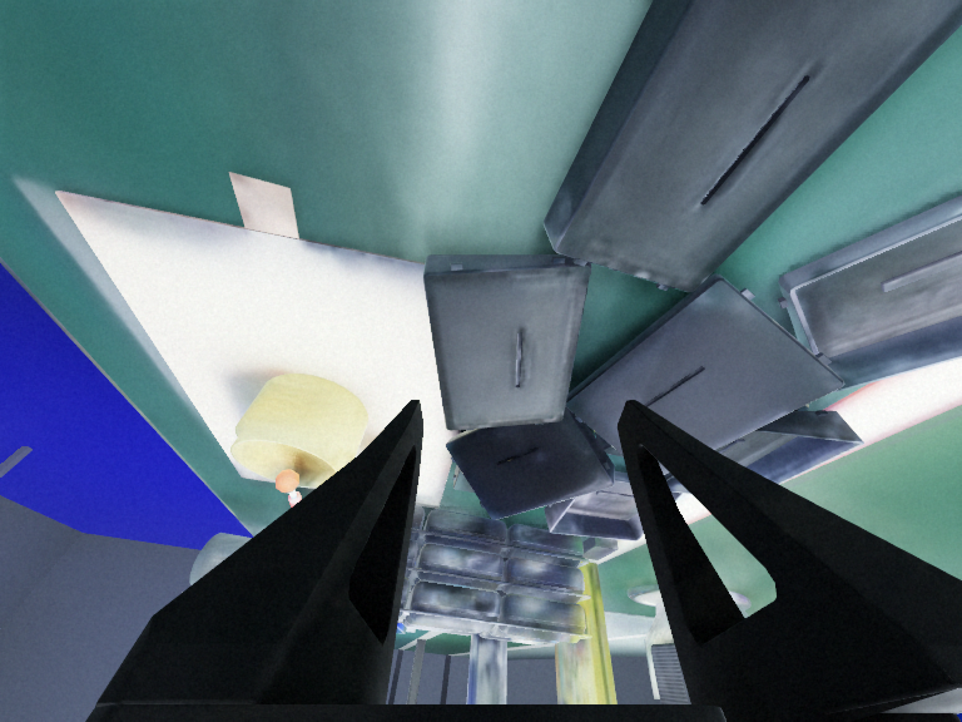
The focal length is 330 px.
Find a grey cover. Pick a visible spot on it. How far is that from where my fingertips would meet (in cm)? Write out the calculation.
Where the fingertips would meet: at (522, 413), depth ≈ 11.4 cm
Grey cover: at (497, 303), depth ≈ 11.3 cm
Ahead = object depth - fingertip depth = 11.3 - 11.4 = -0.1 cm
Right of the fingertips ≈ -0.8 cm
Down from the fingertips ≈ -3.8 cm
Distance = sqrt(ahead^2 + right^2 + down^2) = sqrt((-0.1)^2 + (-0.8)^2 + (-3.8)^2) = 3.9 cm
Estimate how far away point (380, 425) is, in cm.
20.4
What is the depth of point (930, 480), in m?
0.204
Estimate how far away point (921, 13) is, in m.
0.063
